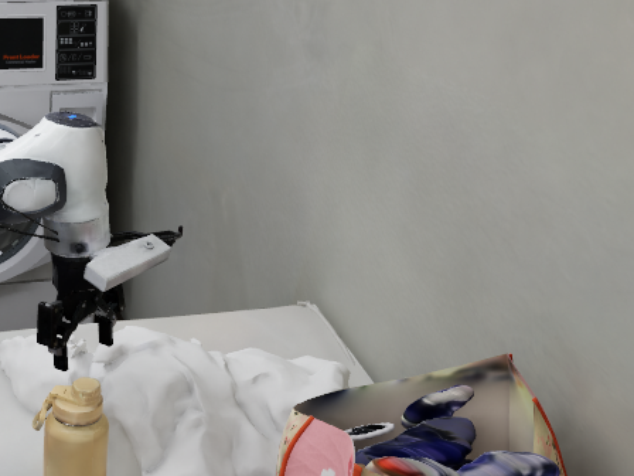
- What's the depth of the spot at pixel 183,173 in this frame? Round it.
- about 3.6 m
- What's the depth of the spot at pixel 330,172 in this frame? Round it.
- about 2.8 m
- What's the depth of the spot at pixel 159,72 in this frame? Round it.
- about 3.8 m
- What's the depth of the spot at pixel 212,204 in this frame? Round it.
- about 3.4 m
